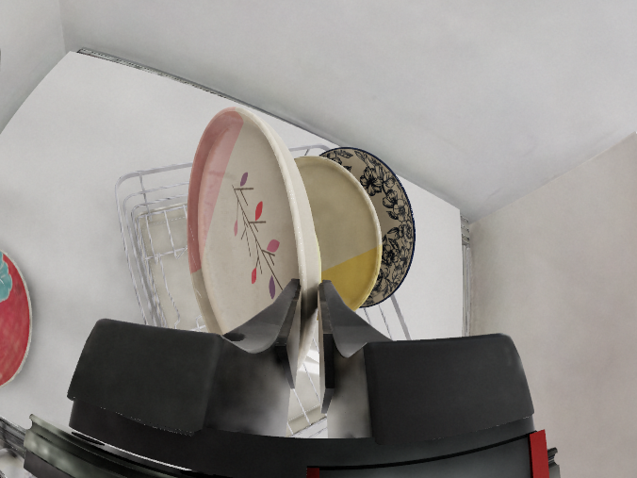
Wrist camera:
(1) The spot at pixel [92, 249] and the spot at pixel [272, 281]: which one is nearer to the camera? Reply in plain English.
Solution: The spot at pixel [272, 281] is closest.
(2) How far does the camera sit from the spot at pixel [122, 88], in mm? Reply in plain English.
Solution: I'd estimate 461 mm.
(3) I need to know which is nearer the camera, the spot at pixel [388, 429] or the spot at pixel [16, 304]. Reply in plain English.
Solution: The spot at pixel [388, 429] is the nearer one.
